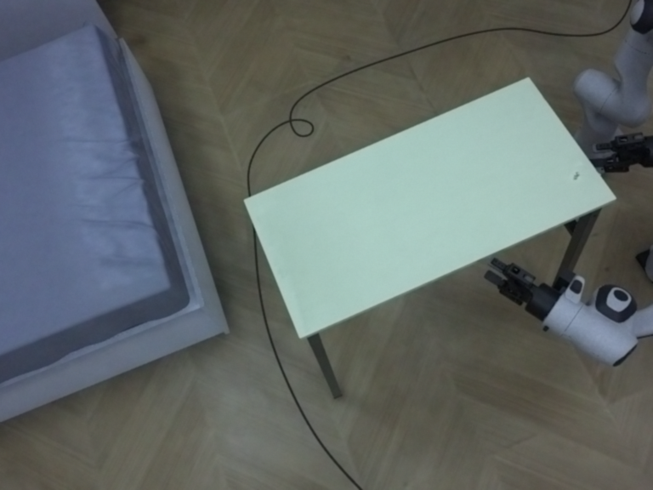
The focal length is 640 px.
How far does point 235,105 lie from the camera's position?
8.817ft

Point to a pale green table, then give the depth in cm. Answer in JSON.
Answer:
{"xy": [431, 222], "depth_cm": 151.1}

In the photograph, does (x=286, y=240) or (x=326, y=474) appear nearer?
(x=286, y=240)

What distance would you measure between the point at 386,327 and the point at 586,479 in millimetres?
764

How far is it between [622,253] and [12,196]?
2046mm

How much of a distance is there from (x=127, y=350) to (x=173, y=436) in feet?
1.084

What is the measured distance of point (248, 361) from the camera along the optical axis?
2217 mm

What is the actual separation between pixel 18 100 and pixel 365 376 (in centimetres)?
153.4

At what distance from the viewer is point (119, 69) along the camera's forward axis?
238.5cm

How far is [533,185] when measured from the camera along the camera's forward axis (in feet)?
4.963

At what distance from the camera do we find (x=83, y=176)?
2065 millimetres

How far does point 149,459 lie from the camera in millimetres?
2123

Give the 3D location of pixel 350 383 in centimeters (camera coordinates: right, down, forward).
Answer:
(8.1, 46.2, 213.8)

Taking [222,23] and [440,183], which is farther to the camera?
[222,23]

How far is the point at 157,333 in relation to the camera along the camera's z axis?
208.8cm

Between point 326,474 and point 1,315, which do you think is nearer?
point 1,315

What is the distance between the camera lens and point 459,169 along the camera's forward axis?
155.8cm

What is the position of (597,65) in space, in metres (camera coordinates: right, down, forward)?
(1.071, -0.711, 2.528)
